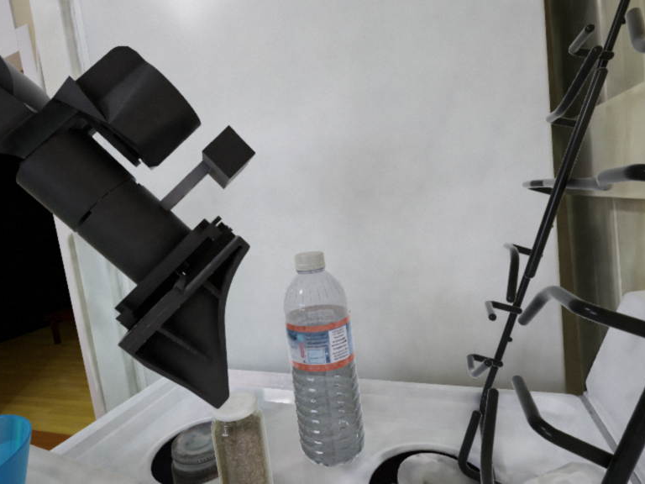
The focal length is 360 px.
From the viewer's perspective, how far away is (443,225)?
443mm

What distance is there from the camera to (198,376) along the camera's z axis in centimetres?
24.5

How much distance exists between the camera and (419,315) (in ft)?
1.527

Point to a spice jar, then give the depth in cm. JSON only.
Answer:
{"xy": [232, 437], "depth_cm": 27.4}

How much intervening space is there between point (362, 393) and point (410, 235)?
198 mm

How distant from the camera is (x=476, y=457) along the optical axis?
332mm

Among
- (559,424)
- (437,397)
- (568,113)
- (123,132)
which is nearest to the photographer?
(123,132)

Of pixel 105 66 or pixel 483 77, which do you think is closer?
pixel 105 66

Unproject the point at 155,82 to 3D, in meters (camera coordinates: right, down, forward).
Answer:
(-0.113, -0.107, 0.235)

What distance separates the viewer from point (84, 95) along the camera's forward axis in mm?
223

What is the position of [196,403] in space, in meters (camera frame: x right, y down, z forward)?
(-0.170, 0.216, 0.471)

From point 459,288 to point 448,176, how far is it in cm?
13.4

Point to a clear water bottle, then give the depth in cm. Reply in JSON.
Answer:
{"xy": [317, 349], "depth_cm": 31.6}

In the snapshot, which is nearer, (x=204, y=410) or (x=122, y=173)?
(x=122, y=173)

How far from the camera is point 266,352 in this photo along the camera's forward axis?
0.540 m

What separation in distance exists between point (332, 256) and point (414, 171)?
14.9cm

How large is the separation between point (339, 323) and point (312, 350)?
34mm

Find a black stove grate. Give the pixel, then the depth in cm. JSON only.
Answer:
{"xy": [624, 460], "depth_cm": 15.0}

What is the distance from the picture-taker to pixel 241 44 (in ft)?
1.595

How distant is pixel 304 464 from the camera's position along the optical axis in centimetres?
34.2
